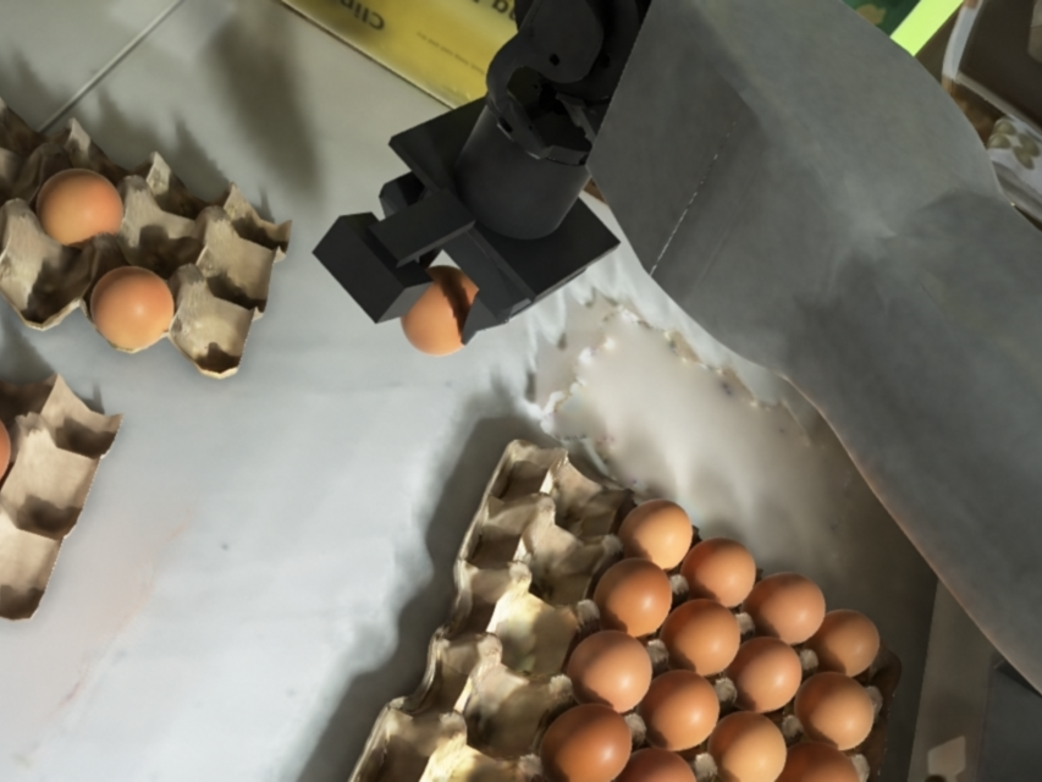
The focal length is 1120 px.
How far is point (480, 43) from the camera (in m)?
0.733
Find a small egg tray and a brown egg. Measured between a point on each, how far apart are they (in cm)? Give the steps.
Small egg tray: pixel (32, 255), depth ≈ 61.6 cm
Brown egg: pixel (122, 299), depth ≈ 58.8 cm
Difference in the image plane ≈ 6.7 cm
Depth difference = 61.6 − 58.8 = 2.8 cm
Distance = √(difference in the image plane² + depth difference²) = √(6.7² + 2.8²) = 7.3 cm
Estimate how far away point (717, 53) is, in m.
0.362
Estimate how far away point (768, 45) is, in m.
0.370
